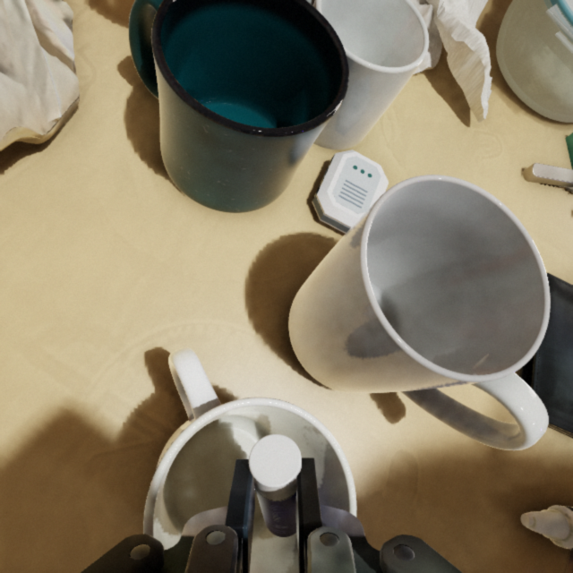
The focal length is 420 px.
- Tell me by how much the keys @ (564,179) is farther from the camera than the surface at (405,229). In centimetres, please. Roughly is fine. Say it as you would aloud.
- Fifteen centimetres
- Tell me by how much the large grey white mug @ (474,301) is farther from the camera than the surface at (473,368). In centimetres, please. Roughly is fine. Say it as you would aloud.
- Three centimetres
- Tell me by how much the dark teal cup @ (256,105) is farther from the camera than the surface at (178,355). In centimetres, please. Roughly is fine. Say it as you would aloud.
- Thirteen centimetres
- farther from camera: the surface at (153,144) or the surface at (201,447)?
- The surface at (153,144)
